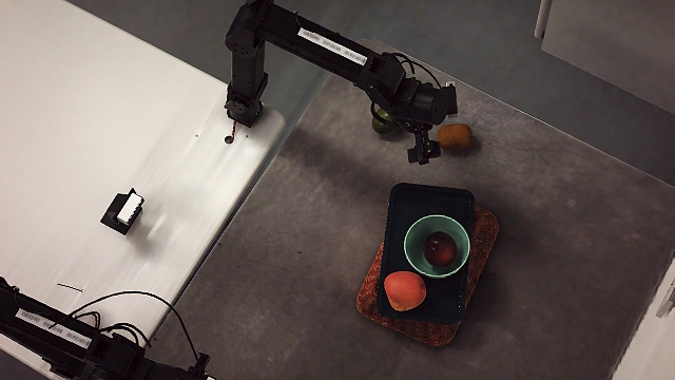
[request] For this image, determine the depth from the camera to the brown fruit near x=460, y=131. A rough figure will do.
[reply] about 2.2 m
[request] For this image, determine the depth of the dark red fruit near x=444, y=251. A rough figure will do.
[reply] about 2.0 m
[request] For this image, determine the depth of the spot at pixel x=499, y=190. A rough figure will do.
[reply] about 2.2 m
